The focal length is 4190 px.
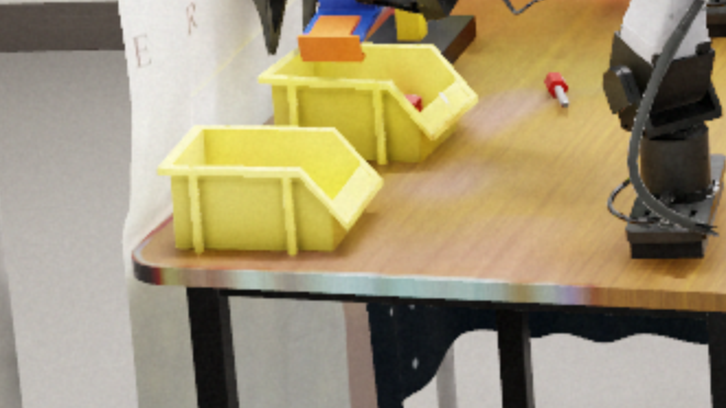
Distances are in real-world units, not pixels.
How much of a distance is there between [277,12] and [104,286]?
1.822 metres

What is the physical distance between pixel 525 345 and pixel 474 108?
65.4cm

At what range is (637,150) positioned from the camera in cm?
356.3

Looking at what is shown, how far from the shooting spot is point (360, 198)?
3720mm

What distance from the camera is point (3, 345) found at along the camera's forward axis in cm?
367.3

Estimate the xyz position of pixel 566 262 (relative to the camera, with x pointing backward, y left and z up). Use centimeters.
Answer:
(-362.7, -17.7, -5.0)

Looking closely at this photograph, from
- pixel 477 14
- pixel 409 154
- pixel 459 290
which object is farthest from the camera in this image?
pixel 477 14

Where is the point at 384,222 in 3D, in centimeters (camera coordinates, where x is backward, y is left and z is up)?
(-375.7, -2.0, -1.7)

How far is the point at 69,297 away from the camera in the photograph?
5.752 meters

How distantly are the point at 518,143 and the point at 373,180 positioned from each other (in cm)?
22.2

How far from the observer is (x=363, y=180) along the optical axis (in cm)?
374.6

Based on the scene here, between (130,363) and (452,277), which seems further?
(130,363)

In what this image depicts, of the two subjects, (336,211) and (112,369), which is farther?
(112,369)

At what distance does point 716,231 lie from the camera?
366.9cm

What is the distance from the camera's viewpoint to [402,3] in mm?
3857

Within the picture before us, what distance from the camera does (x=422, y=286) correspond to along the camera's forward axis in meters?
3.618

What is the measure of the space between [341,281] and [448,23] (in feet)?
2.114
